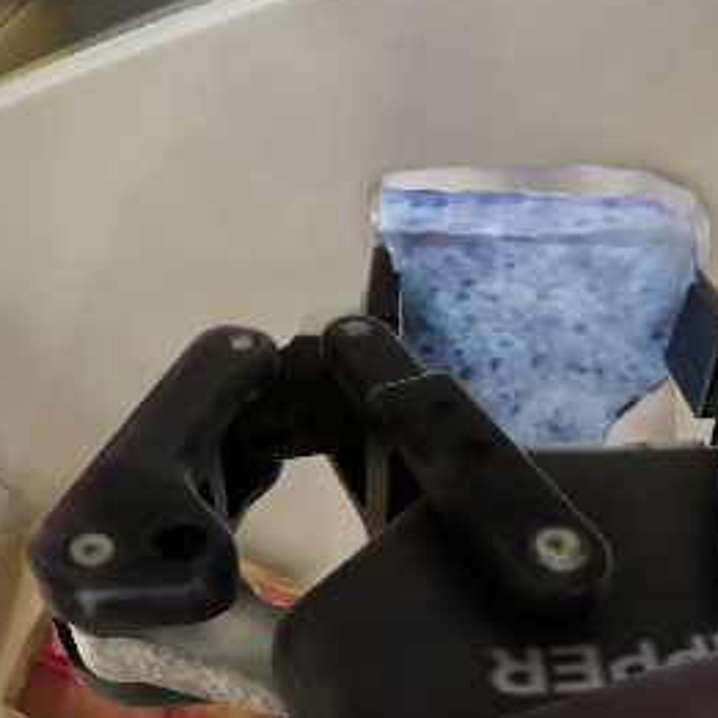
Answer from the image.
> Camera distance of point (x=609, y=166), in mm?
214 millimetres
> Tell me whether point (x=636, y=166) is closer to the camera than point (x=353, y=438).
no
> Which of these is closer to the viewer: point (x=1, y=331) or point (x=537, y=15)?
point (x=537, y=15)
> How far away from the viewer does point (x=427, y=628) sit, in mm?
71 millimetres
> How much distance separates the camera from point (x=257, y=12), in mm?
179 millimetres
